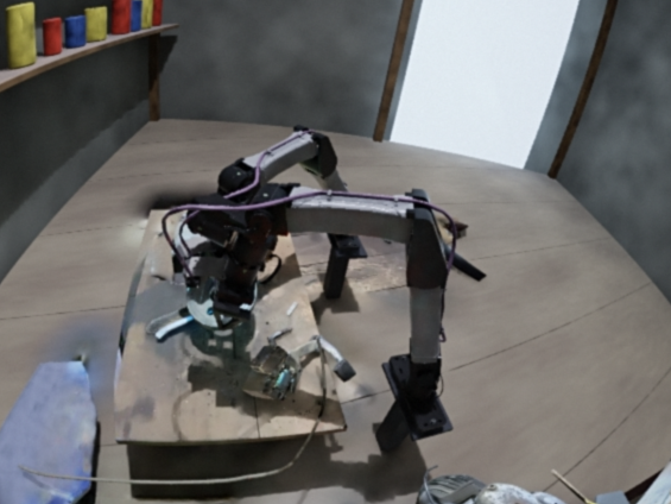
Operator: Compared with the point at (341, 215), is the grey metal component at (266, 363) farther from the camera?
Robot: yes
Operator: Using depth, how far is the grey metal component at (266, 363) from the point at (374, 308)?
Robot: 75.6 centimetres or so.
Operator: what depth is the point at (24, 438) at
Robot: Roughly 60.7 centimetres.
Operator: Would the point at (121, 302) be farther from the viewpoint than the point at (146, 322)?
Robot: yes
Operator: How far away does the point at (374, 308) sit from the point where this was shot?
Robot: Estimated at 140.3 centimetres.
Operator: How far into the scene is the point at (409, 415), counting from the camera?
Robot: Somewhere near 75.8 centimetres.
